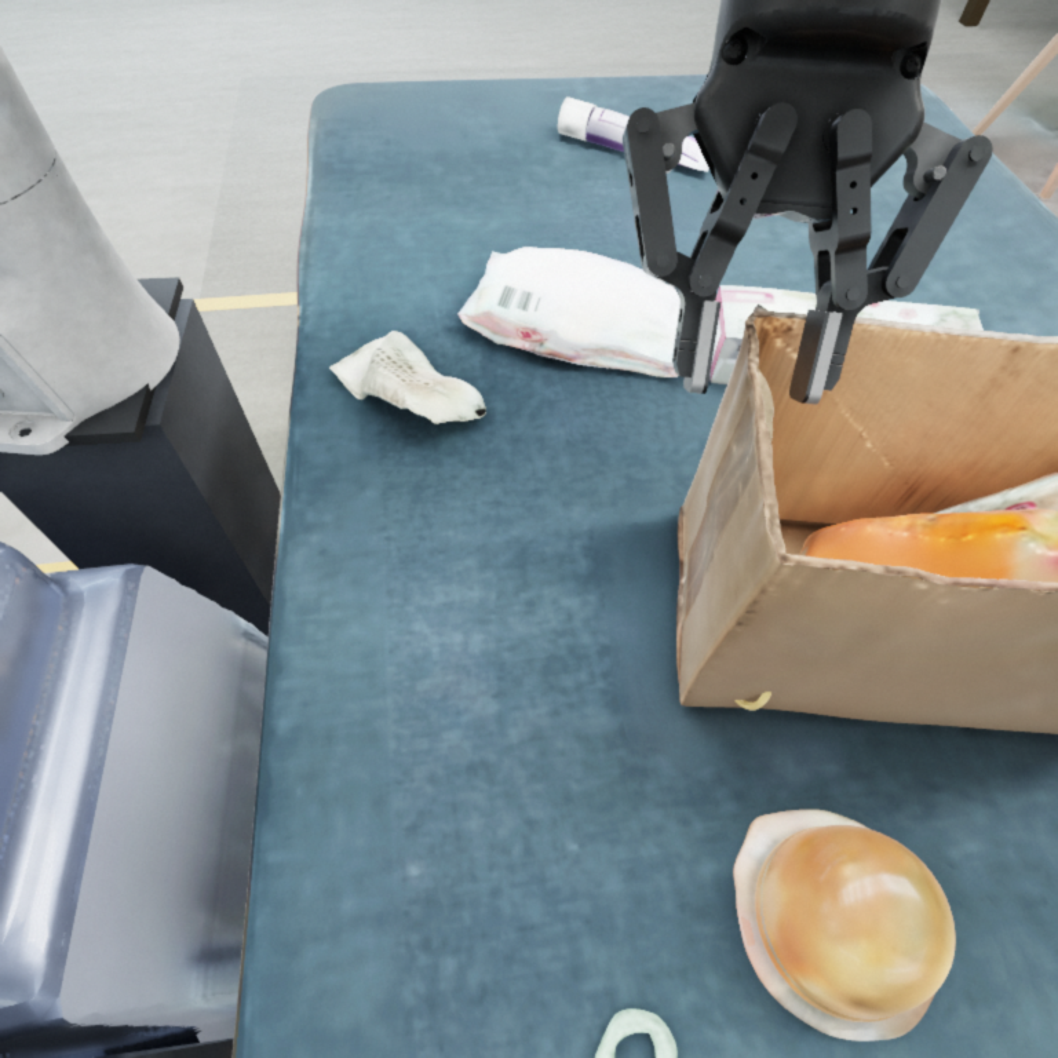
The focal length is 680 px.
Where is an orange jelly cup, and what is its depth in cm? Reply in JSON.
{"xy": [850, 922], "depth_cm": 26.6}
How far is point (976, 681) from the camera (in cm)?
30.7
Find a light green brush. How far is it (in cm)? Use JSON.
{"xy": [610, 1039], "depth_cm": 28.2}
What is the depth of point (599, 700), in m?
0.368
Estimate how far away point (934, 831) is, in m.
0.335
